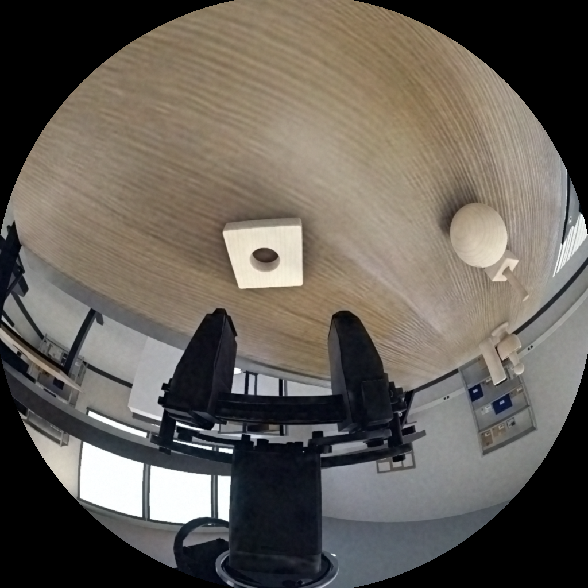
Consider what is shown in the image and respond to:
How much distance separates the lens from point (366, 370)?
2.77 inches

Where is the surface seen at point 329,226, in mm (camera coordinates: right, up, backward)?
(21, 39, -113)

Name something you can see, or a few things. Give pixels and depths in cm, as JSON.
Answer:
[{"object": "wooden ball", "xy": [477, 249], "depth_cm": 8.1}, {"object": "square tile", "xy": [252, 235], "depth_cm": 10.5}, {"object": "pale wooden cylinder", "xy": [490, 349], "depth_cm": 25.1}]

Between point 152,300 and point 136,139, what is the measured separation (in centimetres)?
13.1

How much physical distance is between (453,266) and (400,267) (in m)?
0.056

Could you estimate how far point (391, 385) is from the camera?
0.069 meters

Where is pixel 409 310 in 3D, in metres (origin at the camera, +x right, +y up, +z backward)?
(0.110, -0.016, -0.177)

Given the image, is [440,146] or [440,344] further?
[440,344]

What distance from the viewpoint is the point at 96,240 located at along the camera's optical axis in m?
0.101

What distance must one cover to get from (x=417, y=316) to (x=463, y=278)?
6.2 centimetres

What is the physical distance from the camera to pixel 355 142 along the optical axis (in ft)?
0.253

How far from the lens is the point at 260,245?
0.360ft

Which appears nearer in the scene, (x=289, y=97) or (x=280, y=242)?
(x=289, y=97)

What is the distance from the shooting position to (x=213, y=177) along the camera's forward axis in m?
0.088

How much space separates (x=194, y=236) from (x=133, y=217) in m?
0.045

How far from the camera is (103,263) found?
0.118 m

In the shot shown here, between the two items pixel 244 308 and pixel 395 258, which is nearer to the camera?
pixel 395 258

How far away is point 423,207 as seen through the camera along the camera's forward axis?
3.97 inches
